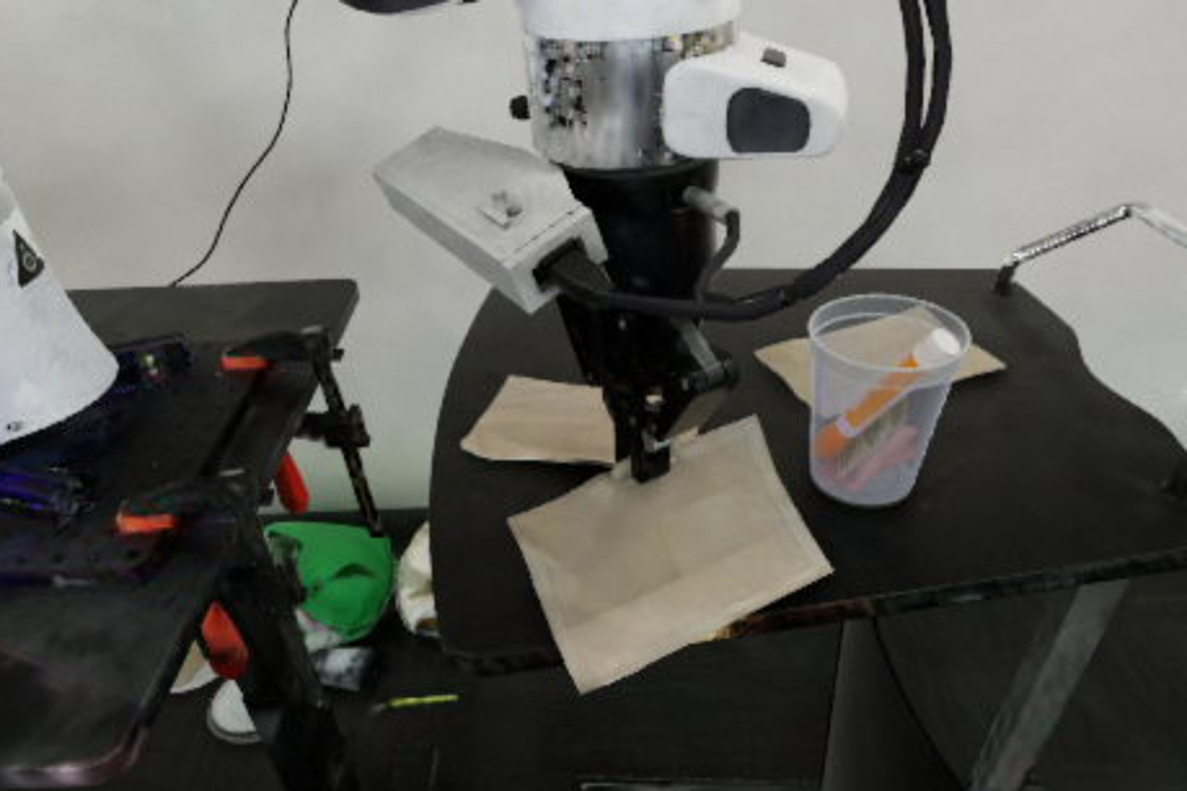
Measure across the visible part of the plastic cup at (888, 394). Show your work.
Actual span ≈ 13.5 cm
Edges: (888, 294), (888, 506)
Span in the image = 506 - 294 = 212 px
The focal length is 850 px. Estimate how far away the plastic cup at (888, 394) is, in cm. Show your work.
Distance from the camera = focal length * actual span / span in the image = 850 * 13.5 / 212 = 54.1 cm
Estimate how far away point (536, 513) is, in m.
0.461
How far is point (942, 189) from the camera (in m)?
1.471
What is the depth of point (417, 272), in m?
1.554
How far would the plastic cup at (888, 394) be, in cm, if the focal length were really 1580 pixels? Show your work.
Distance from the camera = focal length * actual span / span in the image = 1580 * 13.5 / 212 = 100.6 cm
